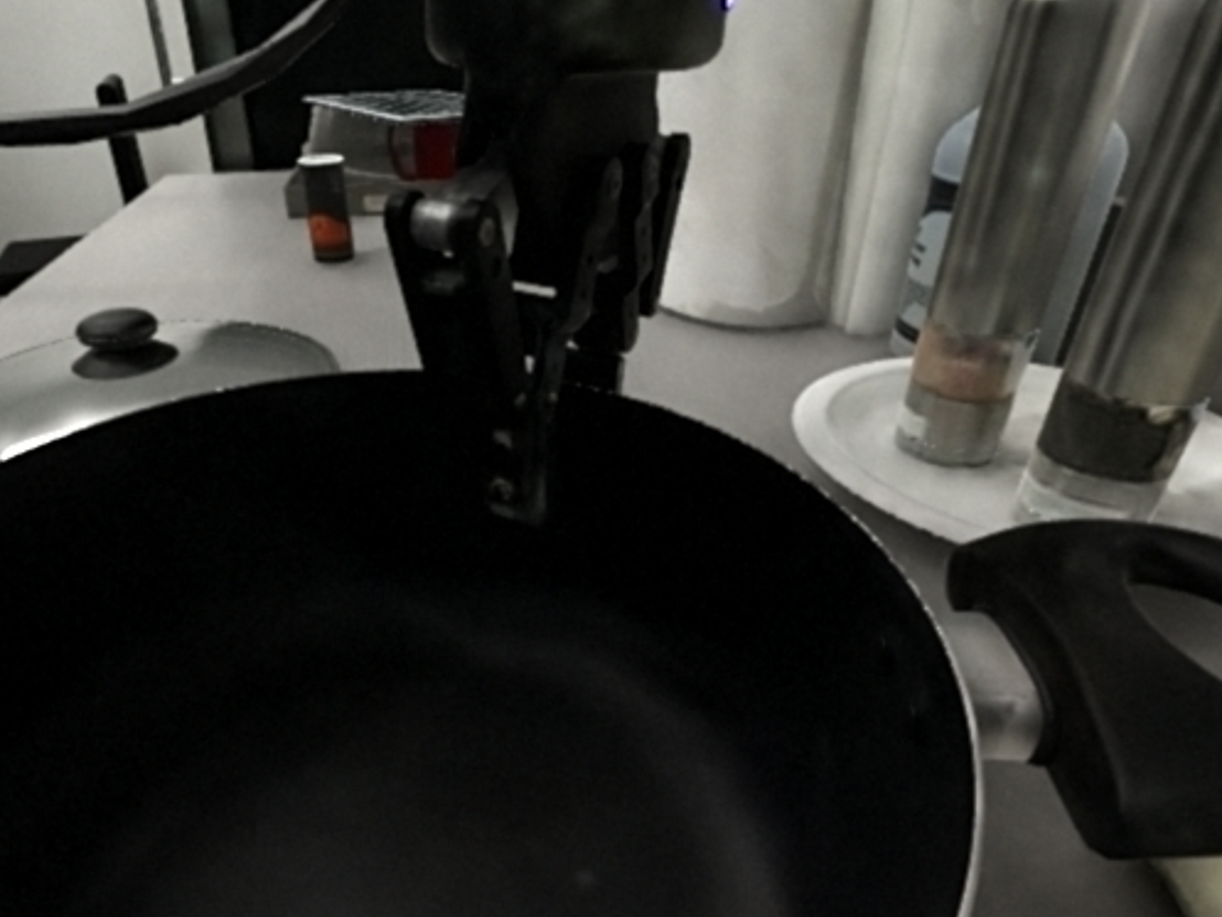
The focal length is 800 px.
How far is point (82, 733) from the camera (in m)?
0.258
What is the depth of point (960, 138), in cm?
46.4
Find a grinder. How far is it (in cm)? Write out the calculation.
Location: (955, 409)
Edge pixels: (943, 466), (979, 334)
Apparent span = √((979 − 943)² + (466 − 334)²) = 137 px
Actual span ≈ 7.0 cm
Depth = focal length × actual span / apparent span = 800 × 7.0 / 137 = 40.9 cm
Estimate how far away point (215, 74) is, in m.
0.121
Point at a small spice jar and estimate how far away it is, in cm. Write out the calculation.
Location: (325, 212)
Edge pixels: (323, 177), (335, 262)
Apparent span = √((335 − 323)² + (262 − 177)²) = 86 px
Actual span ≈ 7.6 cm
Depth = focal length × actual span / apparent span = 800 × 7.6 / 86 = 70.7 cm
